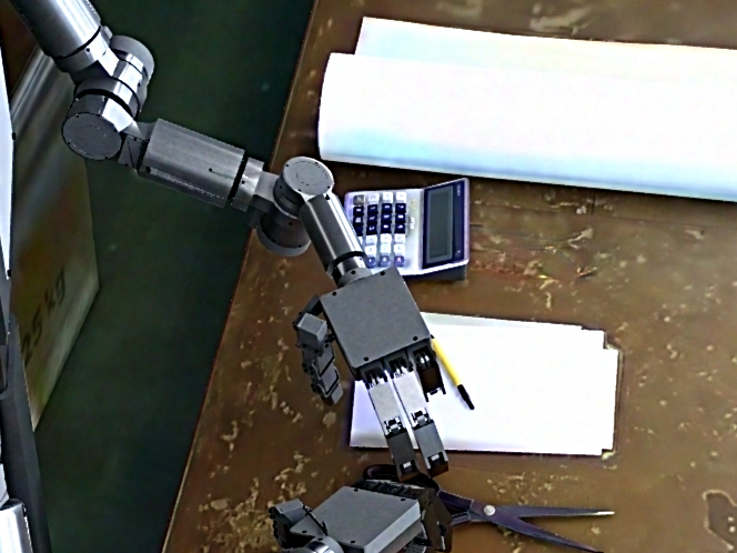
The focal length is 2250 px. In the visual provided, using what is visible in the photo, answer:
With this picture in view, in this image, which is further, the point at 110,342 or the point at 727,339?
the point at 110,342

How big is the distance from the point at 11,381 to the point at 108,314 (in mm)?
1623

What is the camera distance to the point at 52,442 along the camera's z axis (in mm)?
3775

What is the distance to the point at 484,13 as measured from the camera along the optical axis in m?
3.207

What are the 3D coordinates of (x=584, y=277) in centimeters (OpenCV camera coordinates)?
(26.8, 0.1, 278.9)

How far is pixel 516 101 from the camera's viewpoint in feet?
9.290

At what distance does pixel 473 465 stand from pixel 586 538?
0.163m

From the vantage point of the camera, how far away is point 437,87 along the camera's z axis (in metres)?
2.849

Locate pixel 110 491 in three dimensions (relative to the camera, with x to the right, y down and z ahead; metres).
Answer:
(-0.425, 0.354, 3.691)

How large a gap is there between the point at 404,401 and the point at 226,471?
0.772 feet

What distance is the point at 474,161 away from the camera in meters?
2.851

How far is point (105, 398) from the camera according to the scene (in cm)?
385.3

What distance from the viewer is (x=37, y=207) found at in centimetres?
363.6

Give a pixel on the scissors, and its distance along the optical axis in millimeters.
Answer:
(474,514), 2484 millimeters

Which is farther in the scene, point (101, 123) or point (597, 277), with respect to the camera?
point (597, 277)

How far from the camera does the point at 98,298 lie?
404.2 centimetres

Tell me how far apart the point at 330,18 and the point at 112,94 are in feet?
2.131

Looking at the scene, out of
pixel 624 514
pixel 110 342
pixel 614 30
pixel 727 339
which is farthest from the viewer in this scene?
pixel 110 342
